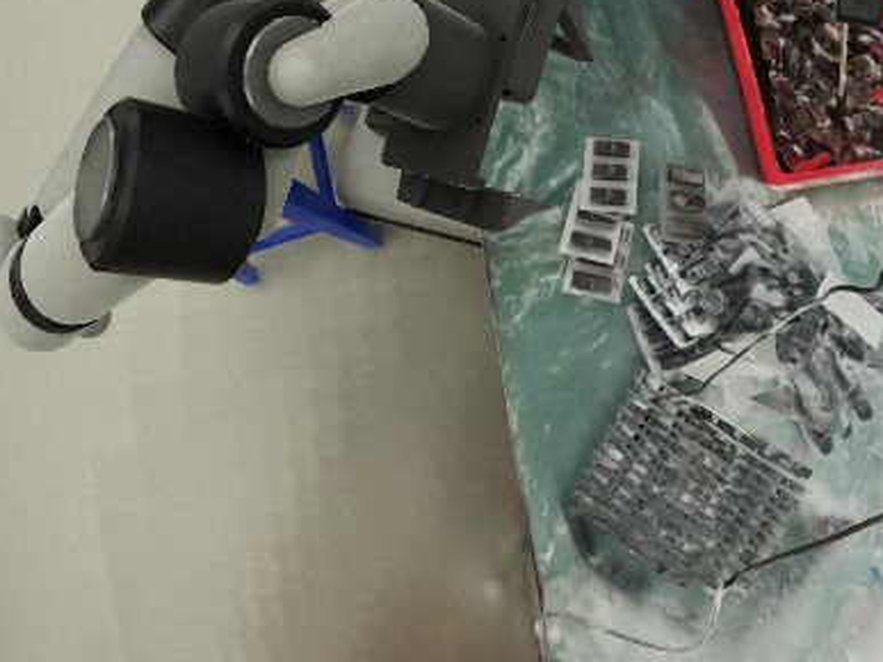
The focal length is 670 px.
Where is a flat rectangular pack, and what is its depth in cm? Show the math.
Location: (674, 222)
Edge pixels: (681, 164), (684, 244)
Size in the image = sqrt((684 - 681)^2 + (244 - 164)^2) = 80 px
Actual size ≈ 8.5 cm
Distance from the camera = focal length * actual size / size in the image = 670 * 8.5 / 80 = 71.2 cm
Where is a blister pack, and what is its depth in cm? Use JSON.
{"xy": [580, 272], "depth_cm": 71.5}
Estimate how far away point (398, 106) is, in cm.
28.5
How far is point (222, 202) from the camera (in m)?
0.216
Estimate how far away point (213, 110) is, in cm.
22.3
